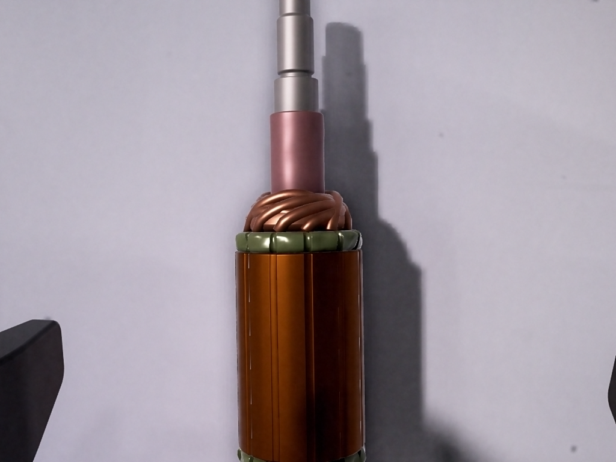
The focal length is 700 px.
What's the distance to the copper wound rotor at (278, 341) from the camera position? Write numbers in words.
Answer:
sixteen centimetres
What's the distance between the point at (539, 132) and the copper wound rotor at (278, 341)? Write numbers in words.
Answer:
nine centimetres
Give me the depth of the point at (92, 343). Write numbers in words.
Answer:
nineteen centimetres
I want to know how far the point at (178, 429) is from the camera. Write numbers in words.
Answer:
nineteen centimetres
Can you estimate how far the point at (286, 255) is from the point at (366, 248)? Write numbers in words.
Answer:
four centimetres
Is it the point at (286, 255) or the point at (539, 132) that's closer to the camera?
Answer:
the point at (286, 255)
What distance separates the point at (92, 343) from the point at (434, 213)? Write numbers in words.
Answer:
ten centimetres
